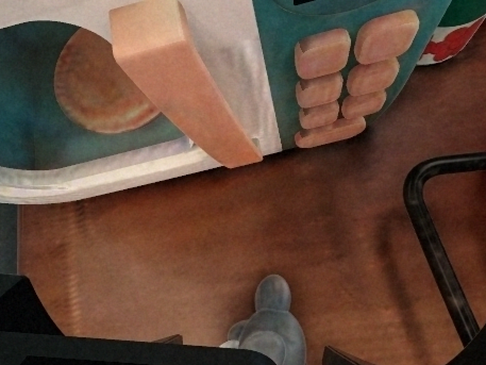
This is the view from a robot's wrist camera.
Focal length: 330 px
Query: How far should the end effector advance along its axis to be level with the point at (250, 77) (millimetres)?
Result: 14
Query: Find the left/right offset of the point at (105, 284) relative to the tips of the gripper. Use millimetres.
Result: 91 left
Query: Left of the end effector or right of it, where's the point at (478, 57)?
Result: right
